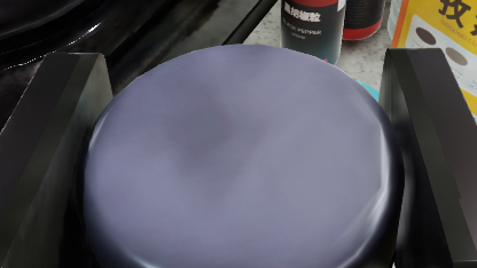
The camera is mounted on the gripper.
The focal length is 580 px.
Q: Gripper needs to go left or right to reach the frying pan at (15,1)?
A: left
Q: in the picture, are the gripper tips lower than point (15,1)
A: yes
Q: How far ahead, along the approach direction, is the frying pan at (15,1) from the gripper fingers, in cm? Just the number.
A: 20.2
